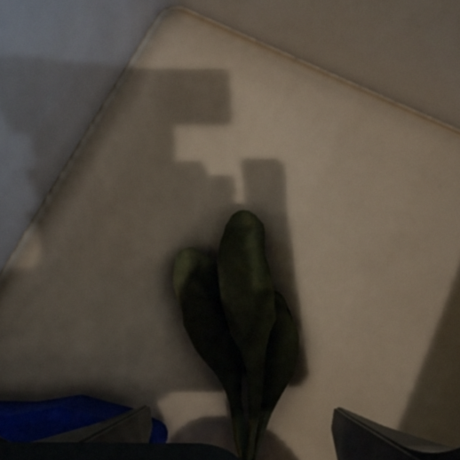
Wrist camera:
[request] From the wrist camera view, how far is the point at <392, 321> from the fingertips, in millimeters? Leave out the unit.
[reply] 105
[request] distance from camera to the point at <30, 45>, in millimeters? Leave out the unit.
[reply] 166
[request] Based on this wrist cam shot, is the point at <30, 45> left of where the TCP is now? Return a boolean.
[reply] True
